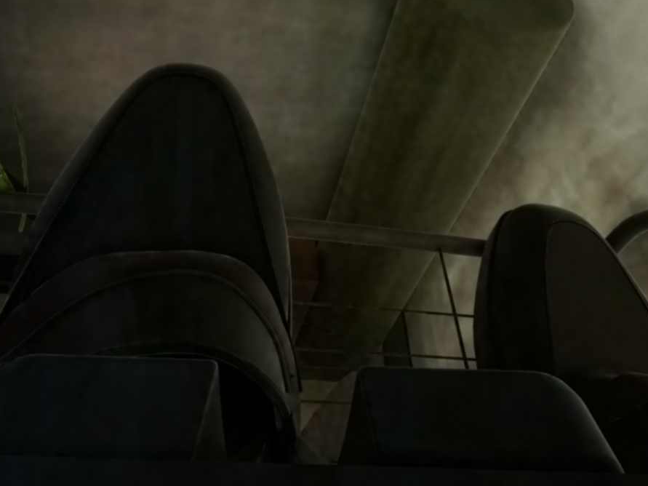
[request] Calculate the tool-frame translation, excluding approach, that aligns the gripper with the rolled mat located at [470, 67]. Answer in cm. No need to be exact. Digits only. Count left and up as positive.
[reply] (-14, 2)
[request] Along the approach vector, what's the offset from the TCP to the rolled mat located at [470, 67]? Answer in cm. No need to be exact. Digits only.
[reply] 34
